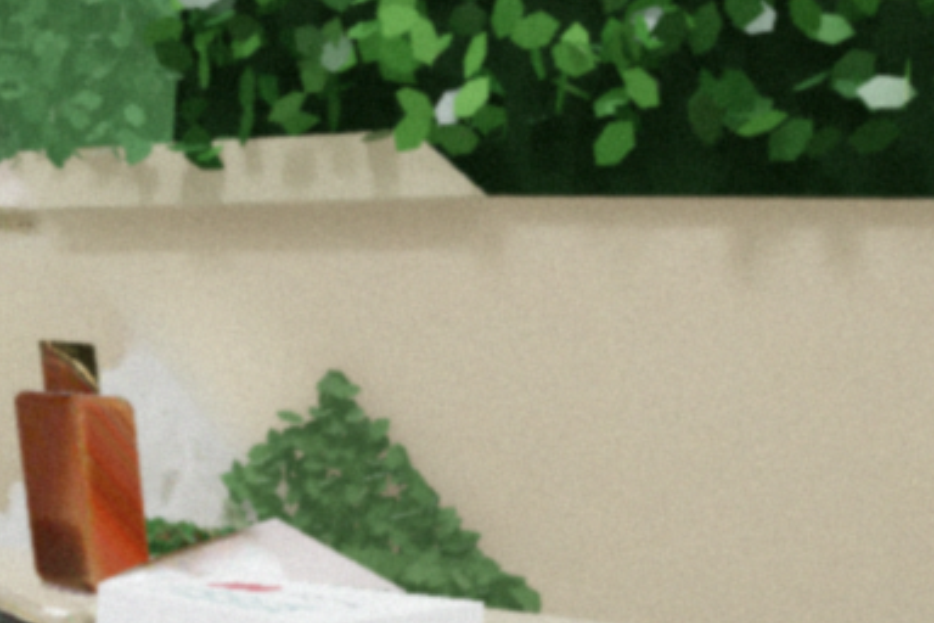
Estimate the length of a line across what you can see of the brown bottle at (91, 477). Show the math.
Physical size: about 4.9 cm
Endpoints: (24, 485), (140, 472)
Apparent size = sqrt((140 - 24)^2 + (485 - 472)^2) = 117 px
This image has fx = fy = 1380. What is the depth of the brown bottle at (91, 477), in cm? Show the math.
Distance from the camera = focal length * physical size / apparent size = 1380 * 4.9 / 117 = 57.8 cm
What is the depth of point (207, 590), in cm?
45.7
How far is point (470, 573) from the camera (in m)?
0.630
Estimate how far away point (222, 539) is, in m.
0.522
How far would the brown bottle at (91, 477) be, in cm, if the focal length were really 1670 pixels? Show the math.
Distance from the camera = focal length * physical size / apparent size = 1670 * 4.9 / 117 = 69.9 cm
